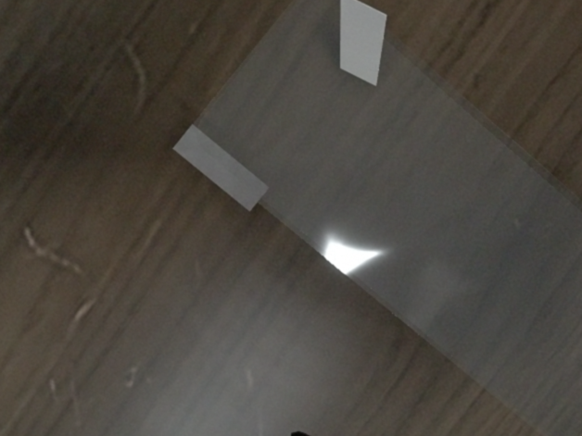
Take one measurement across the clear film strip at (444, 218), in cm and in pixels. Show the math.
Real size ≈ 6.0 cm
Edges: (380, 296), (511, 139)
Size in pixels = sqrt((511 - 380)^2 + (296 - 139)^2) = 204 px
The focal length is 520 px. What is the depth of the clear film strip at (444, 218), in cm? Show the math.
Depth = focal length * real size / size in pixels = 520 * 6.0 / 204 = 15.3 cm
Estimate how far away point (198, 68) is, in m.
0.15
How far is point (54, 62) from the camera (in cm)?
14.6
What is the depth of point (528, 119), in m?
0.15
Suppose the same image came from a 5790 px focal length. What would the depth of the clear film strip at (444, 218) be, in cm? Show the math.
Depth = focal length * real size / size in pixels = 5790 * 6.0 / 204 = 170.3 cm
